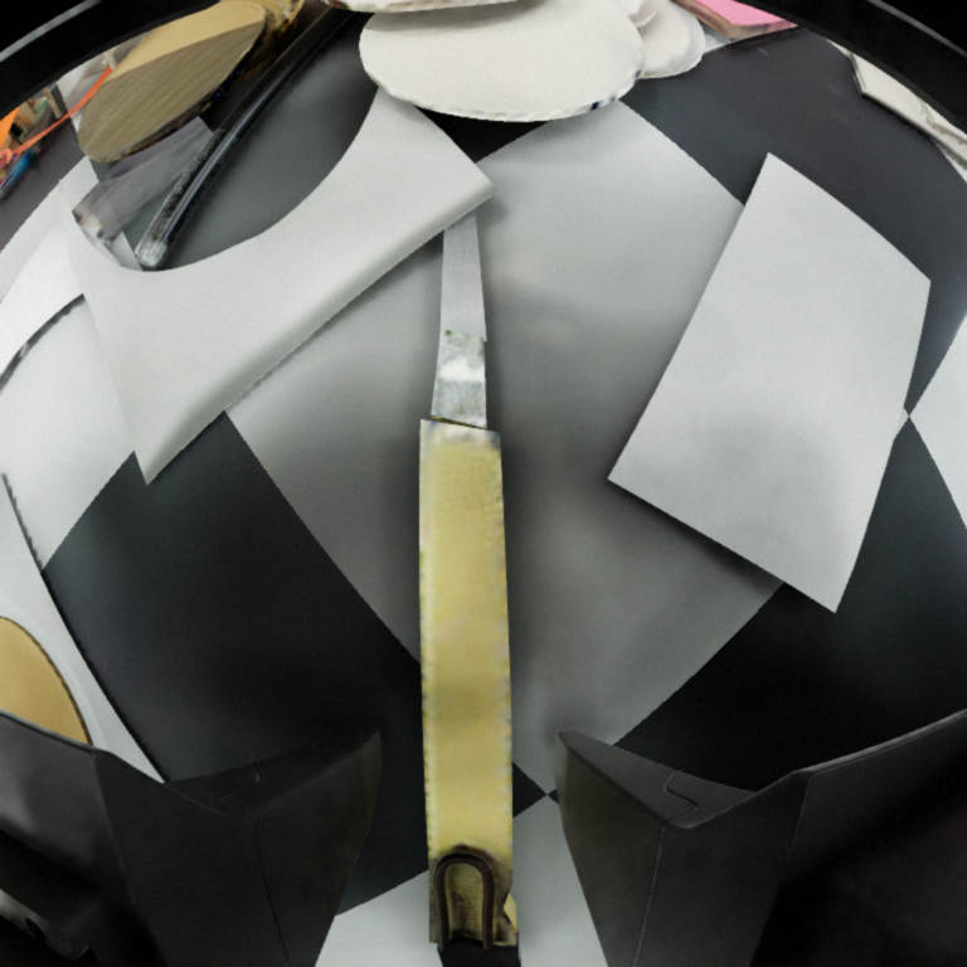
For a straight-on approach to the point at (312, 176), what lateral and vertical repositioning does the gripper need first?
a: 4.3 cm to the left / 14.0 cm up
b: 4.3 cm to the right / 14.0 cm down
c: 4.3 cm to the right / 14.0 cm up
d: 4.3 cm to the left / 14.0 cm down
a
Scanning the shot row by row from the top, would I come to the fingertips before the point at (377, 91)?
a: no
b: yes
a
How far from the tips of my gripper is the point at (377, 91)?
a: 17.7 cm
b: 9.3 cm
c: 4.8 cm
a
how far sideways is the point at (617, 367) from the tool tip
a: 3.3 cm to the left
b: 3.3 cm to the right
b
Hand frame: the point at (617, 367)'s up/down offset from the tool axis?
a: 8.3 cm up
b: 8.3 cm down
a
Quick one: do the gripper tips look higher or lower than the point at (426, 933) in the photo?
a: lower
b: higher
b
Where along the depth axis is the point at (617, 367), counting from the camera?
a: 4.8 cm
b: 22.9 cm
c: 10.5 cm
c
